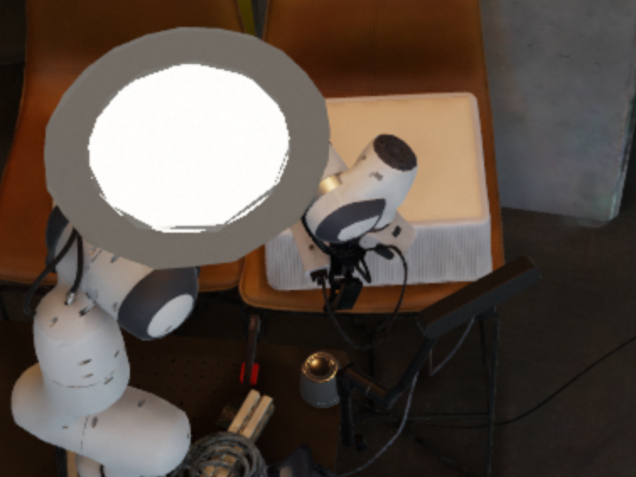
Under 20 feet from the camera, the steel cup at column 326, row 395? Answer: Yes
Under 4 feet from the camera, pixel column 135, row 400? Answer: No
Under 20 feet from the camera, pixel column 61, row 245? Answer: Yes
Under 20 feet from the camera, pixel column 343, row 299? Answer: Yes
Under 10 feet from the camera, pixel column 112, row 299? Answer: Yes
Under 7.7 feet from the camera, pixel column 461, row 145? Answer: No
